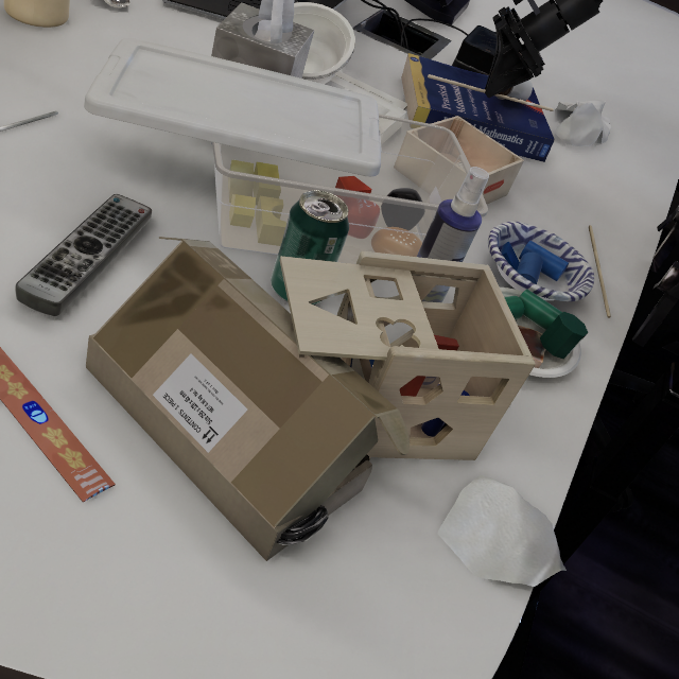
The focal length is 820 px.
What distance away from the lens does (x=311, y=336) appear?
27.47 inches

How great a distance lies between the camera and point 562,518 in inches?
55.23

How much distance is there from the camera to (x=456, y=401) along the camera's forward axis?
2.480 ft

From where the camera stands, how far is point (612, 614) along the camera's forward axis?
1.682m

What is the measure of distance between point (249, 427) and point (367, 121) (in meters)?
0.487

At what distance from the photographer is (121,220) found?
0.913 meters

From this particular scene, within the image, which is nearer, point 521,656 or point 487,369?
point 487,369

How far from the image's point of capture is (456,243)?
35.41 inches

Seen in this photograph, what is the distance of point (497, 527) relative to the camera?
2.504ft

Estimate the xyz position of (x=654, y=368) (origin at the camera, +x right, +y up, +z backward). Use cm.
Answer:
(89.9, -8.3, -234.5)

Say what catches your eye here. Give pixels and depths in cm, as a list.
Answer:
- remote control [105, 230]: 89.2 cm
- wooden shape sorter [495, 368]: 73.2 cm
- brown cardboard box [291, 432]: 67.3 cm
- white lid [308, 116]: 99.1 cm
- crumpled tissue [511, 543]: 75.4 cm
- blue cylinder [553, 271]: 109.5 cm

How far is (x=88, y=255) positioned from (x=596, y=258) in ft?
2.338

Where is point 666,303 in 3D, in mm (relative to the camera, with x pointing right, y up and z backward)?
(423, 46, -1061)

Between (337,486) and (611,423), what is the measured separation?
1582mm

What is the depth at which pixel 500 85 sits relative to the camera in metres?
1.317

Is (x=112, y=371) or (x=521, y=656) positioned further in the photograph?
(x=521, y=656)

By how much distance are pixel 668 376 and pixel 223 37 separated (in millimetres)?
809

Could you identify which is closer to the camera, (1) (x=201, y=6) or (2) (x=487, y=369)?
(2) (x=487, y=369)
